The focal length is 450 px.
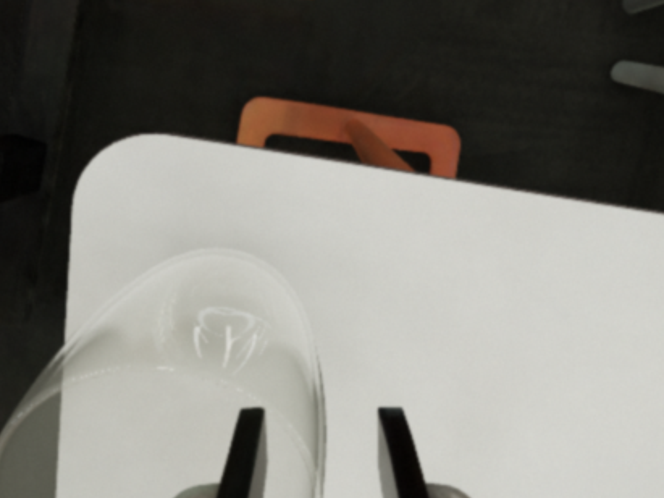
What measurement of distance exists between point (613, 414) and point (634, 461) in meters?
0.038

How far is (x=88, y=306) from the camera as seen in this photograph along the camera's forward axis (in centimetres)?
21.8

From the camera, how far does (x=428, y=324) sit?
235 mm

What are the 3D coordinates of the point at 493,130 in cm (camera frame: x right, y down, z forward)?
(29.8, -22.2, 83.1)

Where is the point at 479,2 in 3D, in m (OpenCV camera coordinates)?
(0.251, -0.424, 0.760)

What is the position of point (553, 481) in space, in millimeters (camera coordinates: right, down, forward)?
(130, 135, 273)

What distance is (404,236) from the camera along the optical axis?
0.717 ft

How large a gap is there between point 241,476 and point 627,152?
984mm

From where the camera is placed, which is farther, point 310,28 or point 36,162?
point 310,28

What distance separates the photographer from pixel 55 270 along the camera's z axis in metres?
0.852

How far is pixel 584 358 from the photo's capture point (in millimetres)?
248

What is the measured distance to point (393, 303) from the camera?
0.752ft

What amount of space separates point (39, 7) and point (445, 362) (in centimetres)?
74.7

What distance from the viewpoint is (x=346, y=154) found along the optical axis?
824 millimetres

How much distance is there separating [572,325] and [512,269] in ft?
0.159

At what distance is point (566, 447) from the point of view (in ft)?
0.873

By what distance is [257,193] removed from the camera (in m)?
0.206

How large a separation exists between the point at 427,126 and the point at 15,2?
2.362 feet

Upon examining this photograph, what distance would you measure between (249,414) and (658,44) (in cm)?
99.8

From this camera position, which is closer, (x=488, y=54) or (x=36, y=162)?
(x=36, y=162)
